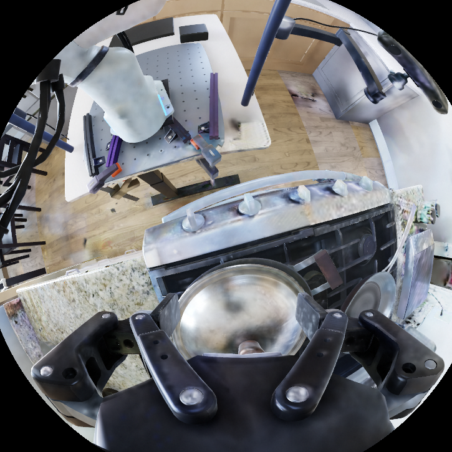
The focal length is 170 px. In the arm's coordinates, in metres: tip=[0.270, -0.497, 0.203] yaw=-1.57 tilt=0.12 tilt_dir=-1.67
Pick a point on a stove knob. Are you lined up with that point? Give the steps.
Stove knob: at (250, 205)
Going straight down, the gripper lands at: (222, 251)
Gap right in the image ≈ 0.056 m
Gap up in the image ≈ 0.096 m
Image right, in the arm's axes = (cos(yaw), sin(yaw)) = (cos(-1.57), sin(-1.57)) = (0.001, -1.000)
Image up, in the arm's axes = (-sin(yaw), cos(yaw)) = (1.000, 0.001)
Move = gap right × image right + gap up × image up = 0.056 × (0.001, -1.000) + 0.096 × (1.000, 0.001) = (0.096, -0.056) m
Target = tip + move = (0.270, -0.497) + (0.096, -0.056) = (0.366, -0.553) m
Length of the move = √(0.096² + (-0.056)²) = 0.111 m
Lined up (within 0.02 m)? 0.111 ≥ 0.02, so no
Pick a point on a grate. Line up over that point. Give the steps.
Grate: at (343, 275)
Going straight down, the gripper lands at: (222, 251)
Gap right in the image ≈ 0.310 m
Gap up in the image ≈ -0.070 m
Image right, in the arm's axes = (cos(yaw), sin(yaw)) = (cos(-1.57), sin(-1.57)) = (0.001, -1.000)
Image up, in the arm's axes = (-sin(yaw), cos(yaw)) = (1.000, 0.001)
Move = gap right × image right + gap up × image up = 0.310 × (0.001, -1.000) + (-0.070) × (1.000, 0.001) = (-0.070, -0.310) m
Target = tip + move = (0.270, -0.497) + (-0.070, -0.310) = (0.200, -0.807) m
Length of the move = √((-0.070)² + (-0.310)²) = 0.318 m
Lined up before the move (within 0.02 m)? 0.318 ≥ 0.02, so no
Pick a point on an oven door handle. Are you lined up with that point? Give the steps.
Oven door handle: at (181, 213)
Going straight down, the gripper lands at: (222, 251)
Gap right in the image ≈ -0.101 m
Gap up in the image ≈ 0.085 m
Image right, in the arm's axes = (cos(yaw), sin(yaw)) = (cos(-1.57), sin(-1.57)) = (0.001, -1.000)
Image up, in the arm's axes = (-sin(yaw), cos(yaw)) = (1.000, 0.001)
Move = gap right × image right + gap up × image up = -0.101 × (0.001, -1.000) + 0.085 × (1.000, 0.001) = (0.085, 0.101) m
Target = tip + move = (0.270, -0.497) + (0.085, 0.101) = (0.355, -0.396) m
Length of the move = √(0.085² + 0.101²) = 0.132 m
Lined up (within 0.02 m)? 0.132 ≥ 0.02, so no
